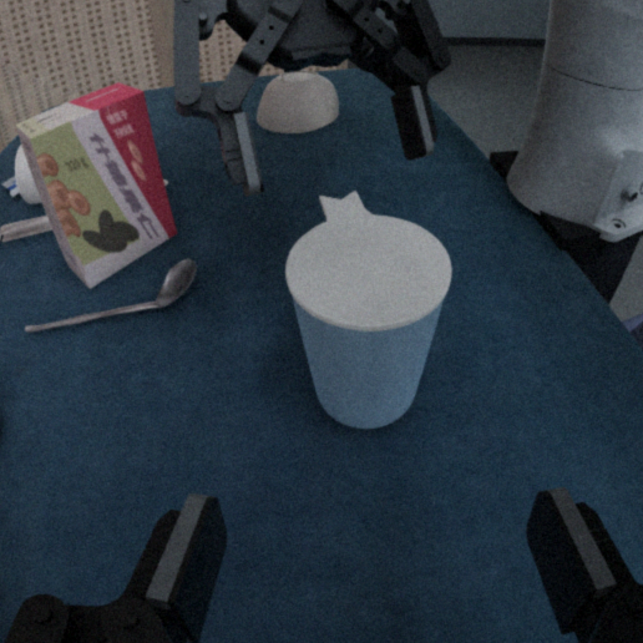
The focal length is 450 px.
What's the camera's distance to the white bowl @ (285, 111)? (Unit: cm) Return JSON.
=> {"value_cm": 53.3}
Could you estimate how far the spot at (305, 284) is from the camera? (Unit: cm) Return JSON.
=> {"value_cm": 20.6}
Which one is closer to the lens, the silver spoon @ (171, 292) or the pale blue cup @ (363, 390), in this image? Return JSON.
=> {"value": "pale blue cup"}
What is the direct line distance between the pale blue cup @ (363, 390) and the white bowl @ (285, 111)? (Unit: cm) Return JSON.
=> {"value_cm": 43.1}
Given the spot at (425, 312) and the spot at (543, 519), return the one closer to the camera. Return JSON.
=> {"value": "spot at (543, 519)"}
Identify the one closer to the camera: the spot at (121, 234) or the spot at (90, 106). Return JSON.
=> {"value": "spot at (90, 106)"}
